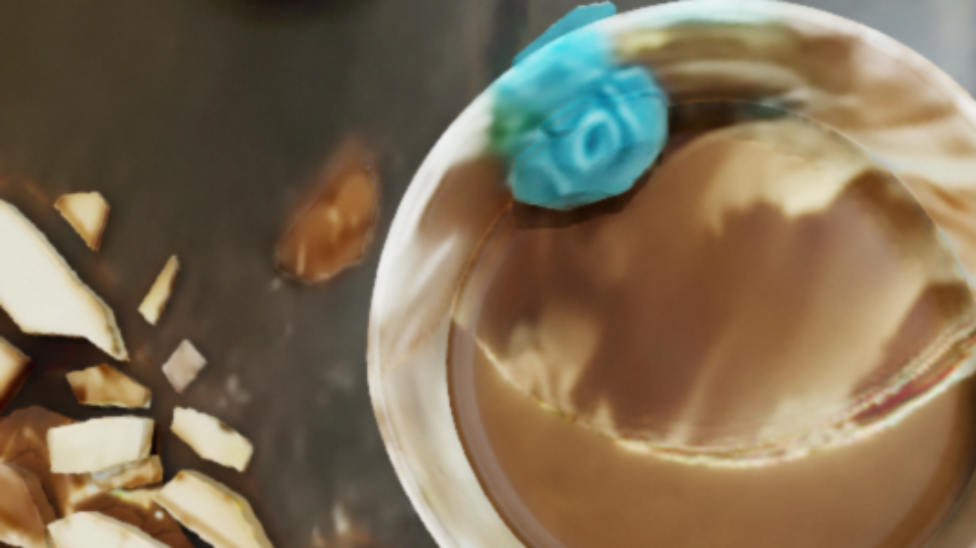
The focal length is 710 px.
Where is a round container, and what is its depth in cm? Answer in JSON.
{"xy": [761, 322], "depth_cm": 20.3}
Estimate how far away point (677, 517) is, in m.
0.201
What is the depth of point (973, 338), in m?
0.183
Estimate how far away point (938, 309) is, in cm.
18.9
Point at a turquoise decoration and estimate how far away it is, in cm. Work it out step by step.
Location: (589, 168)
Edge pixels: (517, 157), (665, 145)
Span in the image = √((665 - 517)² + (157 - 145)²) = 148 px
Real span ≈ 4.5 cm
Depth = focal length × real span / span in the image = 710 × 4.5 / 148 = 21.6 cm
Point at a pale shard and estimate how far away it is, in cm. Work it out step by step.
Location: (42, 295)
Edge pixels: (17, 323), (74, 271)
Span in the image = √((74 - 17)² + (323 - 271)²) = 77 px
Real span ≈ 4.1 cm
Depth = focal length × real span / span in the image = 710 × 4.1 / 77 = 37.8 cm
